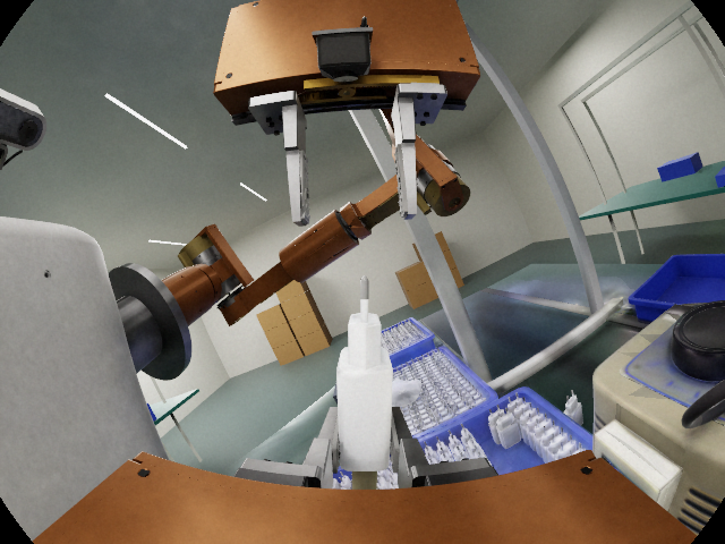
<question>Say the depth of the white charger near <366, 366>. (in inches) Just the number.</question>
<answer>4.6</answer>
<question>Of the spot at pixel <510, 331> and the spot at pixel <402, 390>, which has the smaller depth?</question>
<answer>spot at pixel <402, 390></answer>
<question>Which is nearer in depth, the spot at pixel <66, 401> or the spot at pixel <82, 359>?</question>
<answer>spot at pixel <66, 401></answer>
<question>From the camera's viewpoint, is the spot at pixel <126, 278> closer in than the spot at pixel <443, 427>? Return a boolean.</question>
<answer>true</answer>
<question>depth from camera for the spot at pixel <326, 48>
(in inches) Just the number.</question>
<answer>4.1</answer>
<question>How long would a straight line from the white charger near <366, 366> to the spot at pixel <326, 48> be in inches? Just the number.</question>
<answer>5.5</answer>
